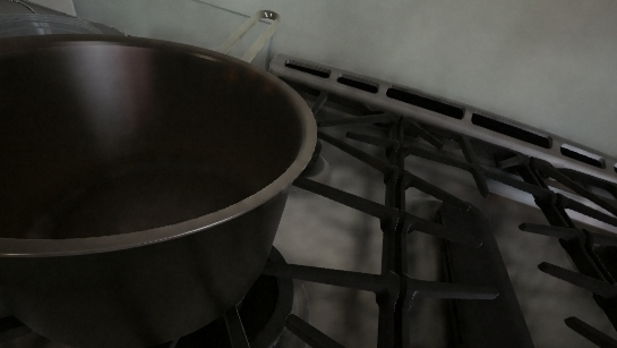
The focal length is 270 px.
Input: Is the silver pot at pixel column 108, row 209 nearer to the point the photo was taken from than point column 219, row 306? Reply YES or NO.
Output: NO
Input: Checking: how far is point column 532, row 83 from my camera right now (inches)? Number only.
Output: 18.7
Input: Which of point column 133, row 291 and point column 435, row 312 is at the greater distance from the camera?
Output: point column 435, row 312
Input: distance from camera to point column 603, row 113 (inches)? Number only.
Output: 18.6
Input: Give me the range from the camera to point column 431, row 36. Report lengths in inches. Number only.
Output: 18.7
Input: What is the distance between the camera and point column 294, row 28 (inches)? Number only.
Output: 20.6
